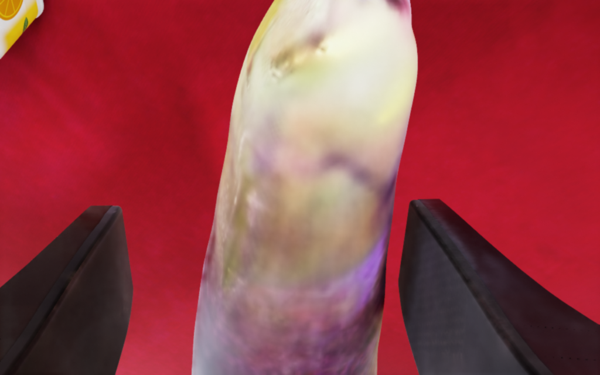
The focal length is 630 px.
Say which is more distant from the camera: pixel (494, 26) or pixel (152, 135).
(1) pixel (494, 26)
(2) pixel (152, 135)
2
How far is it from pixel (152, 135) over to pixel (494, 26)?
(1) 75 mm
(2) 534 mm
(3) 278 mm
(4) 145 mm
4
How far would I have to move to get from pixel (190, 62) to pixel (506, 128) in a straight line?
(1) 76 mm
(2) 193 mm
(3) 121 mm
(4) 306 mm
3
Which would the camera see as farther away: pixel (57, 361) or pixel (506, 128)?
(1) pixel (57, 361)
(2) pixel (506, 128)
2
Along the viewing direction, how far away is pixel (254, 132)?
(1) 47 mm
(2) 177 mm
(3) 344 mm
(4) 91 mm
4
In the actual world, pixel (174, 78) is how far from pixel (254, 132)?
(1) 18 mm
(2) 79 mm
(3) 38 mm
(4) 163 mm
4
